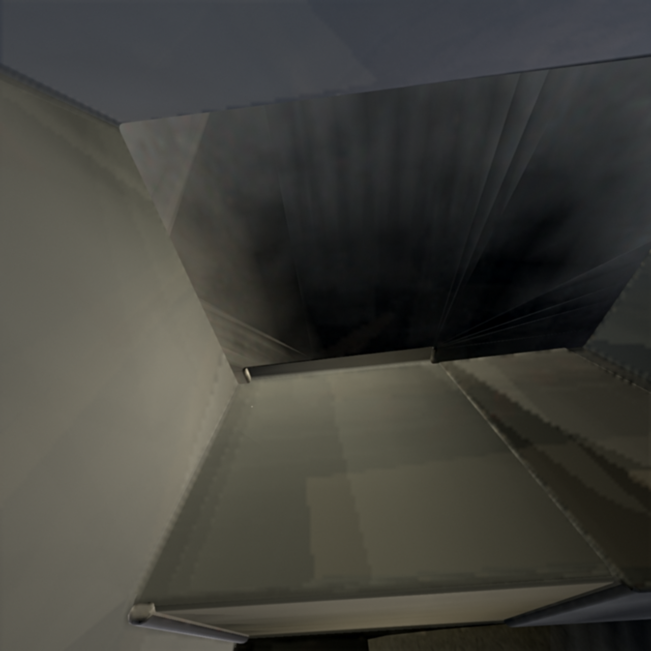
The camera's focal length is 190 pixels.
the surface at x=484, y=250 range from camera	0.094 metres
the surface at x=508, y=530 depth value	0.061 metres
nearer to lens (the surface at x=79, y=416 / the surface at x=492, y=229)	the surface at x=79, y=416
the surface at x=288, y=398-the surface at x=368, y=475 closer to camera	the surface at x=368, y=475
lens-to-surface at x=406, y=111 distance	0.069 metres
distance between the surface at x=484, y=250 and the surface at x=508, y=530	0.110 metres
